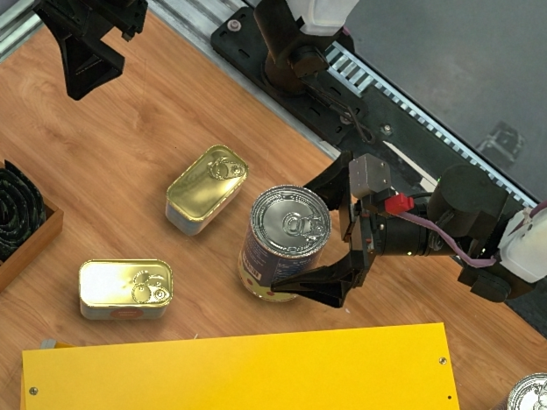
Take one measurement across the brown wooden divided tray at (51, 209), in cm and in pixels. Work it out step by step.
Physical size ≈ 10.4 cm
Edges: (5, 288), (55, 205)
Size in pixels = √((55 - 5)² + (288 - 205)²) = 97 px
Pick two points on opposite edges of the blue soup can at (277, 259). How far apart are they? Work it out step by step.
Physical size ≈ 13.3 cm
Edges: (264, 299), (302, 187)
Size in pixels = √((302 - 264)² + (299 - 187)²) = 118 px
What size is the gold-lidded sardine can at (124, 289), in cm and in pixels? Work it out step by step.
Physical size ≈ 9.8 cm
Edges: (78, 289), (173, 289)
Size in pixels = 173 - 78 = 95 px
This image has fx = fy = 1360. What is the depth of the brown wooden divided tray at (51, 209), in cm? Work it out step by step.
Depth = focal length · physical size / size in pixels = 1360 · 10.4 / 97 = 145.8 cm
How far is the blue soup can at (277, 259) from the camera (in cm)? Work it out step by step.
Depth = focal length · physical size / size in pixels = 1360 · 13.3 / 118 = 153.3 cm
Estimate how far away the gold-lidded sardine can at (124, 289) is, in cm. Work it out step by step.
Depth = focal length · physical size / size in pixels = 1360 · 9.8 / 95 = 140.3 cm
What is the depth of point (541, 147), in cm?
166.5
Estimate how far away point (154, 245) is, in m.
1.502
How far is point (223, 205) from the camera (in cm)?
151.6
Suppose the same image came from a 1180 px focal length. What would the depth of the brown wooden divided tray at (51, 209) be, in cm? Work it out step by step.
Depth = focal length · physical size / size in pixels = 1180 · 10.4 / 97 = 126.5 cm
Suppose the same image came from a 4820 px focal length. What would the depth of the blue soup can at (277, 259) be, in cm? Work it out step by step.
Depth = focal length · physical size / size in pixels = 4820 · 13.3 / 118 = 543.3 cm
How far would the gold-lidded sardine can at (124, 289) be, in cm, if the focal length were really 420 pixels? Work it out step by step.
Depth = focal length · physical size / size in pixels = 420 · 9.8 / 95 = 43.3 cm
